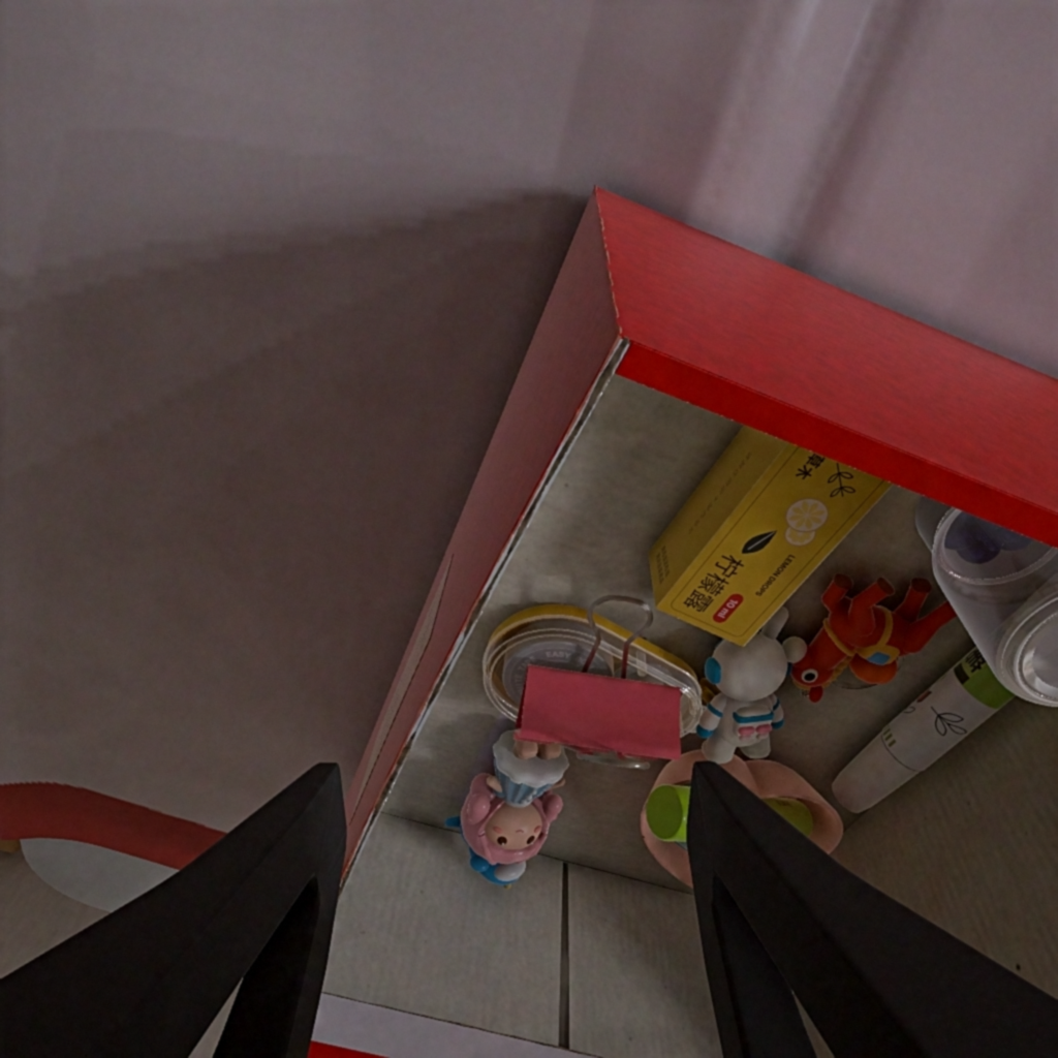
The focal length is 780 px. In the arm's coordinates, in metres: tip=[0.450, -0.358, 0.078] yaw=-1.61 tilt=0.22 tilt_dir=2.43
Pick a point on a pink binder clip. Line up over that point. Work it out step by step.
Pink binder clip: pixel (621, 722)
Going straight down, the gripper lands at: (583, 412)
Error right in the picture ~ 0.019 m
Error up in the picture ~ -0.091 m
Picture right, in the arm's axes = (cos(yaw), sin(yaw)) = (cos(-1.61), sin(-1.61)) = (-0.039, -0.999)
Picture up, in the arm's axes = (-sin(yaw), cos(yaw)) = (0.999, -0.039)
Move = error right * picture right + error up * picture up = 0.019 * (-0.039, -0.999) + (-0.091) * (0.999, -0.039) = (-0.092, -0.015) m
New position = tip + move = (0.450, -0.358) + (-0.092, -0.015) = (0.358, -0.373) m
Length of the move = sqrt((-0.092)**2 + (-0.015)**2) = 0.093 m
Lined up before moving (within 0.02 m)? 0.093 >= 0.02, so no
